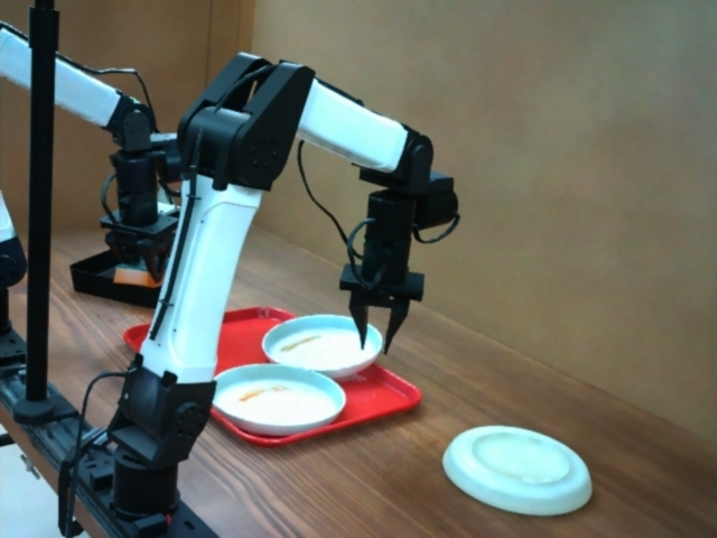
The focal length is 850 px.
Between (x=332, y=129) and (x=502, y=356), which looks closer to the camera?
(x=332, y=129)

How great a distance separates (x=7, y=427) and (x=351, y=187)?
35.33 inches

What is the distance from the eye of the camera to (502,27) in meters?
1.42

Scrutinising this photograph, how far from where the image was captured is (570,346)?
137.8 cm

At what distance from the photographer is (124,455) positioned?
0.82 meters

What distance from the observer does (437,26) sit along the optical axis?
153.5cm

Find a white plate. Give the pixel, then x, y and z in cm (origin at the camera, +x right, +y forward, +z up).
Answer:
(540, 489), at (21.1, 98.4, -25.5)

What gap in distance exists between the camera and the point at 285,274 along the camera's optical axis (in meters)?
1.72

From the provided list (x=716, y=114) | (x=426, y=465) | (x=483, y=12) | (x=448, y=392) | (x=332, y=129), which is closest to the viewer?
(x=332, y=129)

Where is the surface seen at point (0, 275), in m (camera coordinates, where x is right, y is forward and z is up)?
(-0.488, 1.158, -0.008)

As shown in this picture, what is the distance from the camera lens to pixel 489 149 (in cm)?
147.0

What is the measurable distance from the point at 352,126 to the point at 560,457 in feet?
1.63

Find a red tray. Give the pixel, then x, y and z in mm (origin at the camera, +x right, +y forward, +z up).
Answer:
(381, 398), at (33, 1213, -185)

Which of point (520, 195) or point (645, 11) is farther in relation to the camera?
point (520, 195)

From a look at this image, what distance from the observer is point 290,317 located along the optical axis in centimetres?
144.4

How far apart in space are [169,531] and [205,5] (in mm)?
1379

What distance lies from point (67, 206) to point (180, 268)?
113.7cm

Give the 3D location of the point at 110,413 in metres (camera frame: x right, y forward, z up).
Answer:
(-0.318, 1.089, -0.185)

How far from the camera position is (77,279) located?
1472mm
